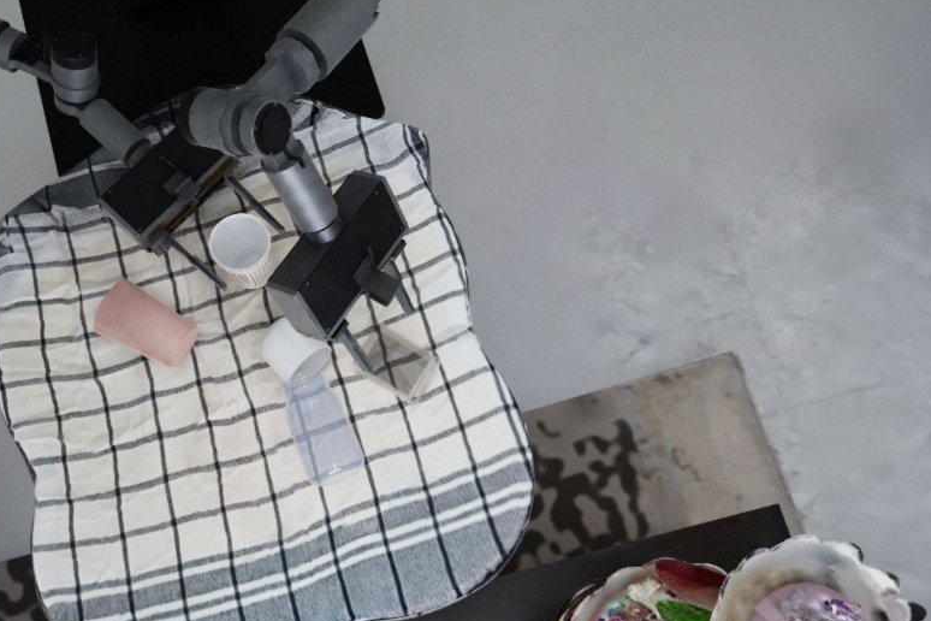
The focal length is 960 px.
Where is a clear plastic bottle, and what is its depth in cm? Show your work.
Location: (334, 439)
Edges: (301, 373), (340, 481)
Size in the image = √((340 - 301)² + (481 - 373)²) = 115 px
True size ≈ 13.2 cm
Distance = focal length · true size / size in the image = 960 · 13.2 / 115 = 110.2 cm
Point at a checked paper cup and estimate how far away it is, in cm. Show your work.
Location: (239, 255)
Edges: (210, 254), (270, 248)
Size in the image = √((270 - 210)² + (254 - 248)²) = 60 px
True size ≈ 7.0 cm
Distance = focal length · true size / size in the image = 960 · 7.0 / 60 = 112.0 cm
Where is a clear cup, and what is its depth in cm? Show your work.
Location: (409, 364)
Edges: (363, 344), (429, 385)
Size in the image = √((429 - 363)² + (385 - 344)²) = 78 px
True size ≈ 9.3 cm
Distance = focal length · true size / size in the image = 960 · 9.3 / 78 = 114.5 cm
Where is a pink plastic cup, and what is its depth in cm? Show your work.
Location: (165, 342)
Edges: (101, 300), (192, 346)
Size in the image = √((192 - 101)² + (346 - 300)²) = 102 px
True size ≈ 11.9 cm
Distance = focal length · true size / size in the image = 960 · 11.9 / 102 = 112.0 cm
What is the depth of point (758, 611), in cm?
92.8
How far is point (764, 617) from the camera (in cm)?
92.3
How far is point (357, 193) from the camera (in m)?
0.966
